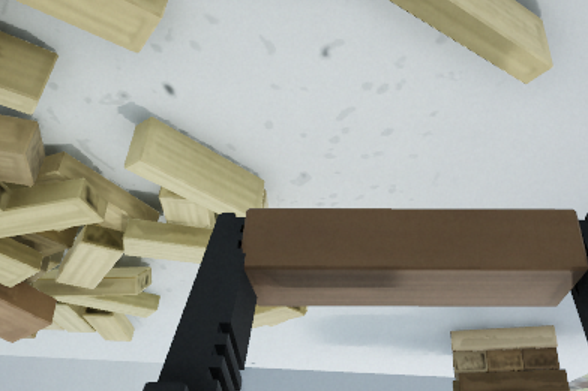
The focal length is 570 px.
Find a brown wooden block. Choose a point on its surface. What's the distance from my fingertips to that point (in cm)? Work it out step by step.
Where the fingertips would meet: pixel (409, 240), depth ≈ 12.1 cm
Brown wooden block: pixel (306, 267), depth ≈ 10.7 cm
Ahead = object depth − fingertip depth = 10.7 − 12.1 = -1.4 cm
Right of the fingertips ≈ -2.0 cm
Down from the fingertips ≈ 0.2 cm
Straight-line distance = √(ahead² + right² + down²) = √((-1.4)² + (-2.0)² + 0.2²) = 2.4 cm
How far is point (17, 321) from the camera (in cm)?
24.1
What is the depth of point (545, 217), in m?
0.113
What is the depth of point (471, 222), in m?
0.112
